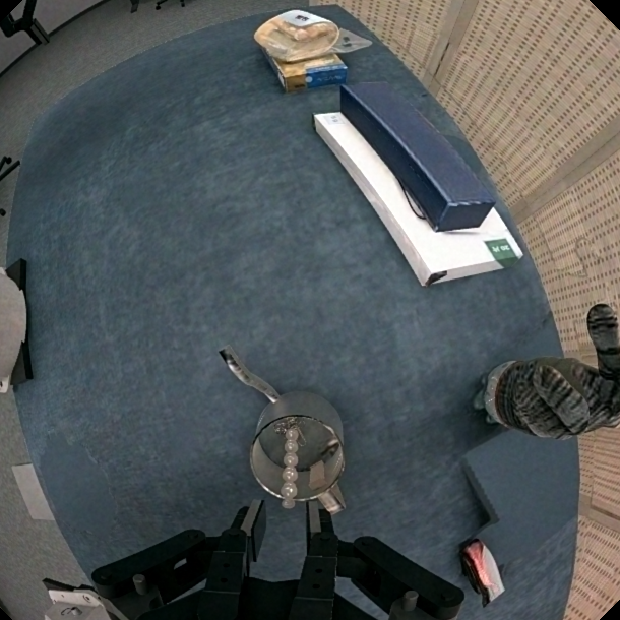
[request] Hey, which is nearer the camera, the beaded rod at [288, 502] or the dark blue box at [471, 221]?
[reply] The beaded rod.
[request] I need to know: is the surface at [585, 282] over 120 cm from the camera?
[reply] Nope.
[request] Compute the depth of the surface at [427, 583] in camera coordinates.
[reply] 6.4 cm.
[request] What's the camera's distance to the surface at [158, 164]?
[reply] 29.7 cm.
[request] From where this photo was taken, how far away is the surface at [272, 296]?
[reply] 27.0 cm.
